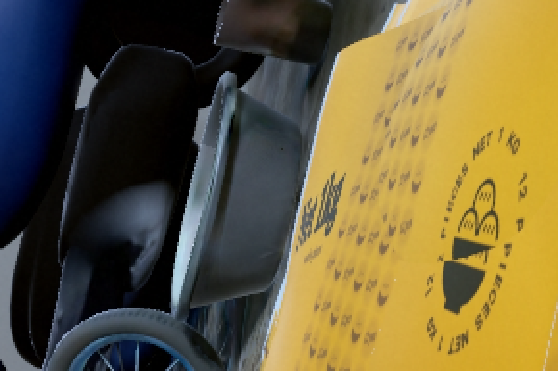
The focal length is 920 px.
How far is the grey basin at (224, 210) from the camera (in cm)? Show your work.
Physical span ≈ 30.9 cm
Opposite edges: (218, 301), (264, 104)
Span in pixels = √((264 − 218)² + (301 − 104)²) = 202 px
Distance = focal length × physical span ÷ span in pixels = 920 × 30.9 ÷ 202 = 140.7 cm
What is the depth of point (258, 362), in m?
1.387
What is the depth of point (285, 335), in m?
0.796
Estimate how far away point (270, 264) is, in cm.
137.3
